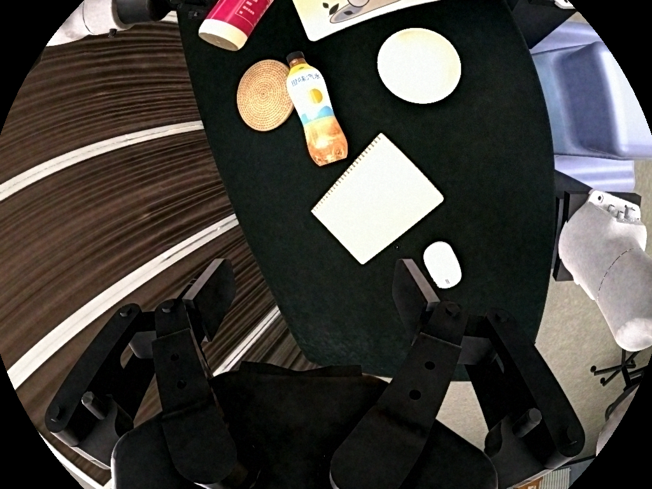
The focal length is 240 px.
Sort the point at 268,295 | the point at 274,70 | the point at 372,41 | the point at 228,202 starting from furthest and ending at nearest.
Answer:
the point at 268,295 → the point at 228,202 → the point at 274,70 → the point at 372,41

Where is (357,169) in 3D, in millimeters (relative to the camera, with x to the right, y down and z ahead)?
(56, -134, 403)

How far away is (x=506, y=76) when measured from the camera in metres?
0.222

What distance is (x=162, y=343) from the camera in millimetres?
48

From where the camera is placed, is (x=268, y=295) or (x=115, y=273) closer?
(x=115, y=273)

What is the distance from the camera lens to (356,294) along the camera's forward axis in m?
0.547

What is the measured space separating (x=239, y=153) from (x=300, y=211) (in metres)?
0.209

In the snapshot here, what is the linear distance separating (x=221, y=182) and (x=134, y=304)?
3.914 ft

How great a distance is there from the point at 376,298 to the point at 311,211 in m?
0.247

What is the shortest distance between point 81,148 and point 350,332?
1.187 metres

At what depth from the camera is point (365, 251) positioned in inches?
18.69

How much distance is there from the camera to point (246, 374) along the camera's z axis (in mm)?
50

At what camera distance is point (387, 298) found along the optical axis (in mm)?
514

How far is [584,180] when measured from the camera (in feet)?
1.309

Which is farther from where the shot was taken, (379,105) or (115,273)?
(115,273)

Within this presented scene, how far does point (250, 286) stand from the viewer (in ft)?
3.716

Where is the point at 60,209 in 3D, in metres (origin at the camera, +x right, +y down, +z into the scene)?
(-0.947, -0.126, 0.452)

